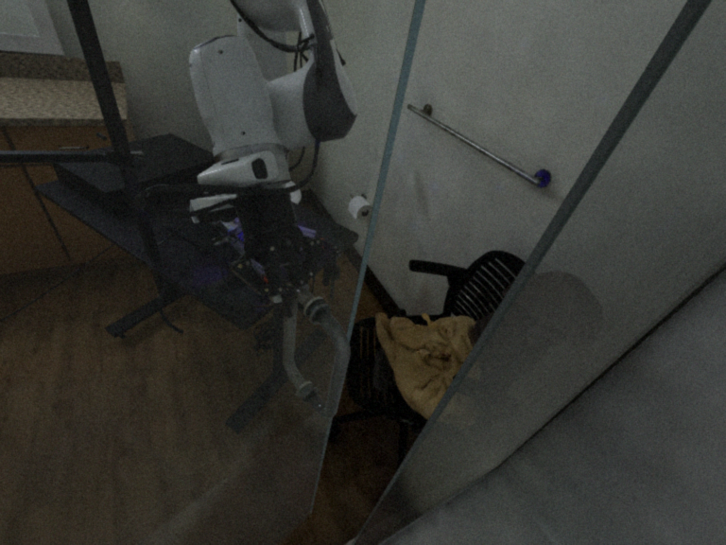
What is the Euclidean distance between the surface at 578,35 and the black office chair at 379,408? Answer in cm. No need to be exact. 116
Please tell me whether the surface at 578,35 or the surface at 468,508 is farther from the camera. surface at 468,508
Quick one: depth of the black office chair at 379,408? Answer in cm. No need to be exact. 104
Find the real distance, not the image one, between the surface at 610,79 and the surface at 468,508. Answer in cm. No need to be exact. 149
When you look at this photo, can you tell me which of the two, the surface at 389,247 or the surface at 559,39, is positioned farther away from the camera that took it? surface at 389,247
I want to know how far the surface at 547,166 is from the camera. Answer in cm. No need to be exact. 100
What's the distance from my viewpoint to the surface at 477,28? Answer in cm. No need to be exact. 112
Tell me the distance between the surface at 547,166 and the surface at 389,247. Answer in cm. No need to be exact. 97
